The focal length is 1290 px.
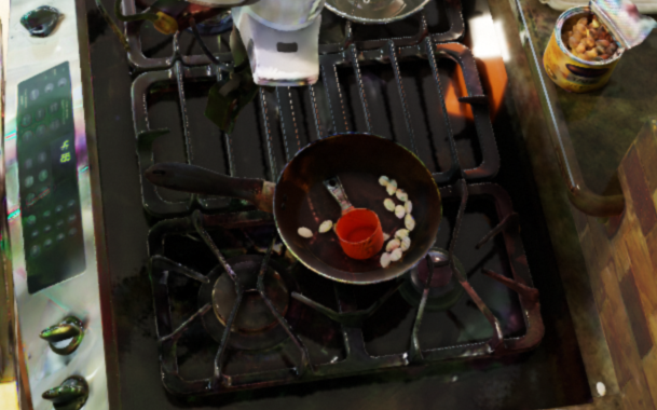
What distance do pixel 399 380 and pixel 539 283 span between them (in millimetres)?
222

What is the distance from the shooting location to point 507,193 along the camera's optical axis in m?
1.628

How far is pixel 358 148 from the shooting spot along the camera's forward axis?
158.3 centimetres

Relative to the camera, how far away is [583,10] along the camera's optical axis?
4.998 ft

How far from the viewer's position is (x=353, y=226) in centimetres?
154.4

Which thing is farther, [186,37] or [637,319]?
[186,37]

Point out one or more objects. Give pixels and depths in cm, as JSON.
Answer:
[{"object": "orange measuring cup", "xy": [366, 230], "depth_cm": 154.4}, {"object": "frying pan", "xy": [370, 156], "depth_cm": 158.7}, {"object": "stove grate", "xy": [498, 345], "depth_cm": 151.6}]

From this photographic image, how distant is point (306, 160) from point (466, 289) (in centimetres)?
24.7

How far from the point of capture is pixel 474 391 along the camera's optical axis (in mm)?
1535

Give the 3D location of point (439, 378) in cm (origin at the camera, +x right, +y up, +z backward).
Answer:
(13.2, -20.6, -153.9)

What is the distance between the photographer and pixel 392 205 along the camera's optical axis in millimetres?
1568

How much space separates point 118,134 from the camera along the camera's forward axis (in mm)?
1657

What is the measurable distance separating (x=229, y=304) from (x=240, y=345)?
5.0 cm

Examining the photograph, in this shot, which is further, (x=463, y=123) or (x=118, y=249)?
(x=463, y=123)

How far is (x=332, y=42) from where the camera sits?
5.733ft

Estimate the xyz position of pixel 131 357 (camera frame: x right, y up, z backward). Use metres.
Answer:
(-0.233, -0.180, -1.521)

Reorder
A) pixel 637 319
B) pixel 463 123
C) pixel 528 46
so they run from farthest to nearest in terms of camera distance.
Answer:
1. pixel 463 123
2. pixel 528 46
3. pixel 637 319

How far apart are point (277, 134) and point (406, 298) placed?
0.278 m
